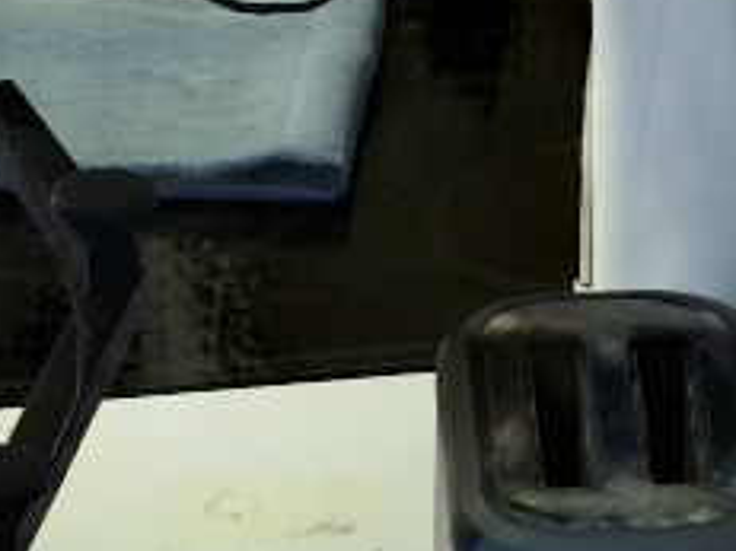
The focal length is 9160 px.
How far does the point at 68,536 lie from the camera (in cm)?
420.5

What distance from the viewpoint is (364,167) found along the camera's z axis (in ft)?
14.826

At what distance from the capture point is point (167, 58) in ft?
15.032

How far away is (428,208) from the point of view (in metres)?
4.479

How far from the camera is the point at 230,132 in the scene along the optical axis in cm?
451.4

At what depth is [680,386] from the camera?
13.071 ft
